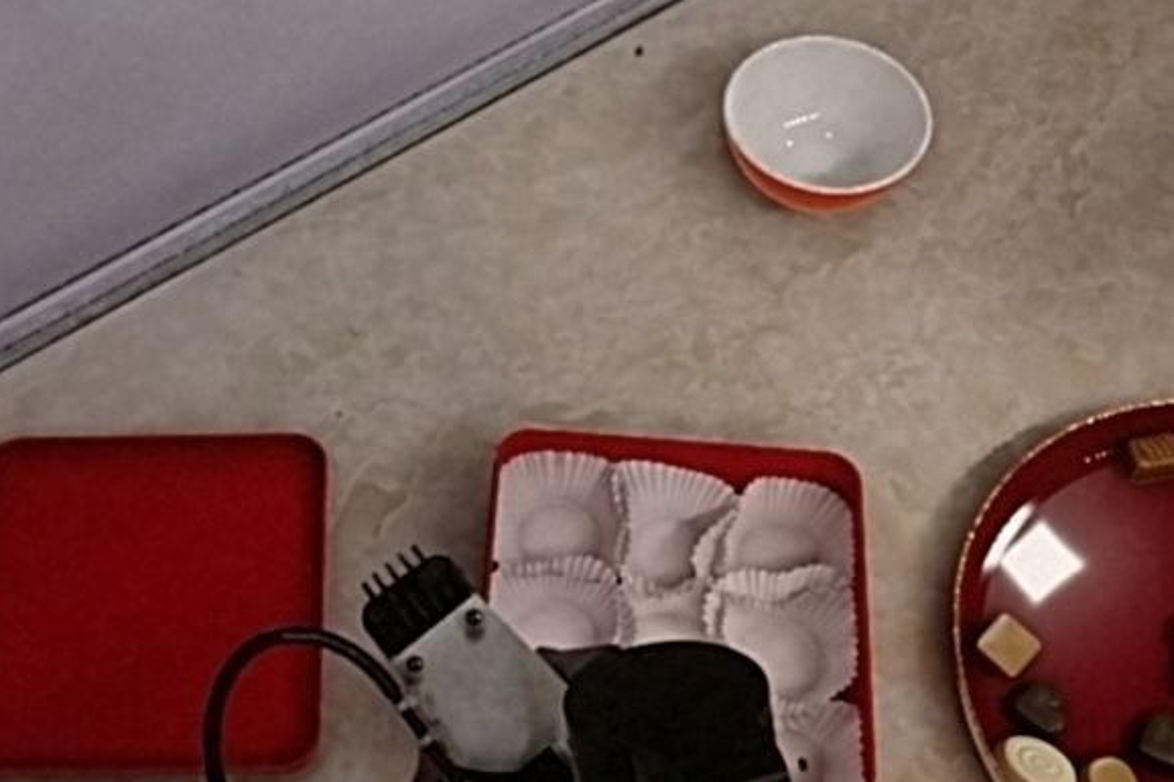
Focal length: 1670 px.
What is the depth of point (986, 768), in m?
0.81
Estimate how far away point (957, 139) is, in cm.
102.1
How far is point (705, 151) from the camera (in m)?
1.02
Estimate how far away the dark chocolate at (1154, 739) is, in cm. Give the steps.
True size ≈ 2.8 cm
Endpoints: (1154, 713), (1154, 773)
Size in pixels = 773 − 713 = 60 px
Distance from the camera = focal length × true size ÷ size in pixels = 1670 × 2.8 ÷ 60 = 77.9 cm
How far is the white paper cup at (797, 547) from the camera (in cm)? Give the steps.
True size ≈ 7.3 cm
Endpoints: (709, 530), (854, 559)
Size in pixels = √((854 − 709)² + (559 − 530)²) = 148 px
Distance from the camera = focal length × true size ÷ size in pixels = 1670 × 7.3 ÷ 148 = 82.4 cm
